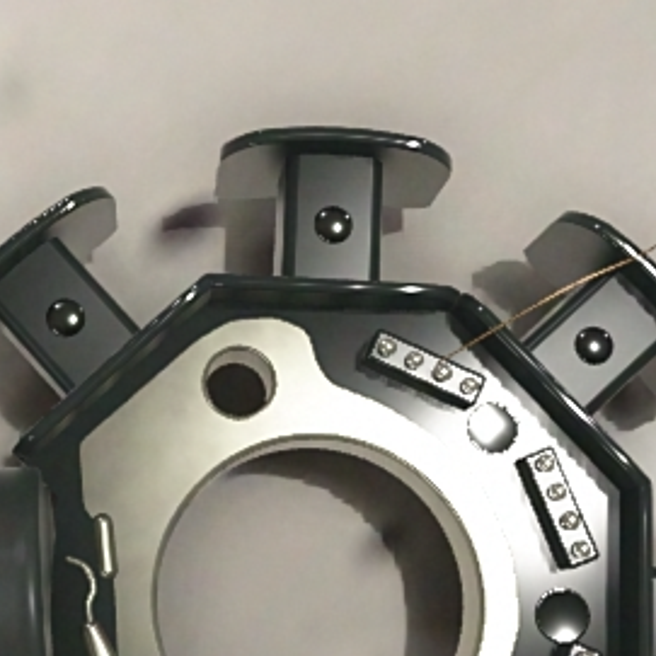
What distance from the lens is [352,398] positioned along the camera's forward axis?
16.7cm

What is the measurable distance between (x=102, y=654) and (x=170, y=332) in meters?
0.03

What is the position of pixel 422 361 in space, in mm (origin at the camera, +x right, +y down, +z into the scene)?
(8, 3, 161)

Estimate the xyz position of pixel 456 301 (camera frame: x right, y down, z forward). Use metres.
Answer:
(0.012, -0.002, 0.165)

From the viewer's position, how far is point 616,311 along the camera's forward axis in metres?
0.17

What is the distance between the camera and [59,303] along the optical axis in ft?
0.54

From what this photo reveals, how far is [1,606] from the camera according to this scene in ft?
0.49

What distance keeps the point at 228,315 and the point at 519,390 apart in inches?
1.08

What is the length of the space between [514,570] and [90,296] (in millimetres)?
46

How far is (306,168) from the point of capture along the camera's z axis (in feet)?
0.55

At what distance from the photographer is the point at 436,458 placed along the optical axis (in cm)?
16.7

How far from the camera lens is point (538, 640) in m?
0.16

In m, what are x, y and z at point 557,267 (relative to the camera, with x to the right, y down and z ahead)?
(0.023, -0.006, 0.180)

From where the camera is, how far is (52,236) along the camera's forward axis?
0.16m

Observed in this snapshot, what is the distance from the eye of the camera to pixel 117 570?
0.530ft

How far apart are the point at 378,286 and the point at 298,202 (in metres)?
0.01

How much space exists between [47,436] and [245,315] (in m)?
0.02
